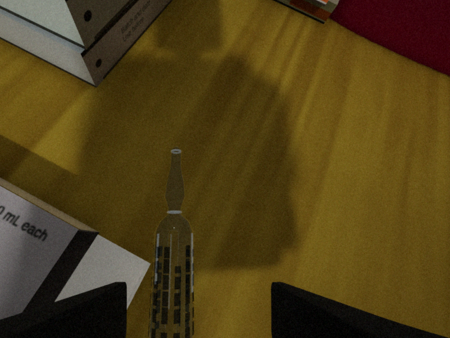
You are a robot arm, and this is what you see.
lens-to-glass vial @ (175, 252) distance (mm): 92
left or right from the gripper to the spot at pixel (130, 293): left
the spot at pixel (130, 293) forward distance from tips along the approach axis (mm): 37
